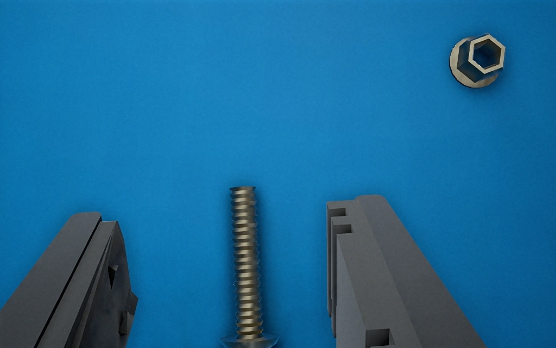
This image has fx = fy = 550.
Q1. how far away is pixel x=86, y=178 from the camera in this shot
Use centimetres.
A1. 9.9 cm.

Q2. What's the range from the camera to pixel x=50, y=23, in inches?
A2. 4.0 in.

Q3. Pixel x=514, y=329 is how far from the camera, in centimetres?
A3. 10.1 cm.

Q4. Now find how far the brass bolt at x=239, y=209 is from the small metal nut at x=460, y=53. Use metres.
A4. 0.050 m.

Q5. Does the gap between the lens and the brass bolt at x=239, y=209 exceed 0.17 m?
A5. No.

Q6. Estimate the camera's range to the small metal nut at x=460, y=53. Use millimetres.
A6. 101 mm.

